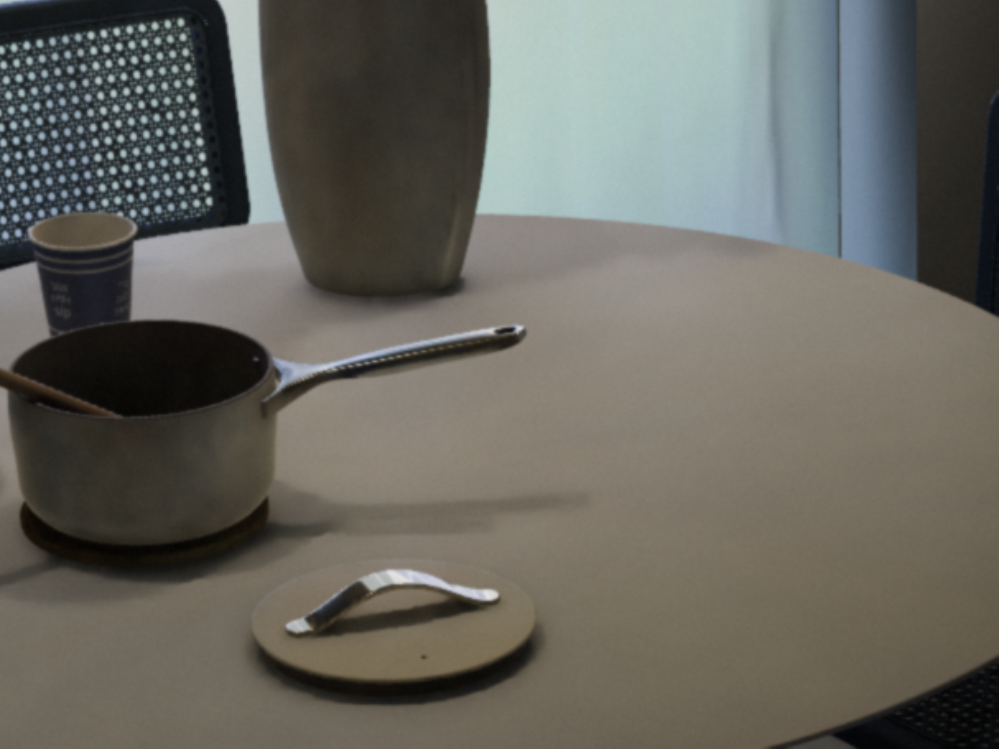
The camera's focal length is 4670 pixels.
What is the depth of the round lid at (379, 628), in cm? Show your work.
Real size ≈ 20.0 cm
Edge pixels: (250, 628), (534, 628)
Apparent size = 534 - 250 = 284 px
Distance = focal length * real size / apparent size = 4670 * 20.0 / 284 = 328.9 cm
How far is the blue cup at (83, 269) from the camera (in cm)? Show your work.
Real size ≈ 7.8 cm
Edge pixels: (39, 279), (133, 259)
Apparent size = sqrt((133 - 39)^2 + (279 - 259)^2) = 96 px
Distance = focal length * real size / apparent size = 4670 * 7.8 / 96 = 379.4 cm
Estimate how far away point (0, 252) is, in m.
4.474
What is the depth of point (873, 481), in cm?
351.3
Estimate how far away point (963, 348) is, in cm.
375.4
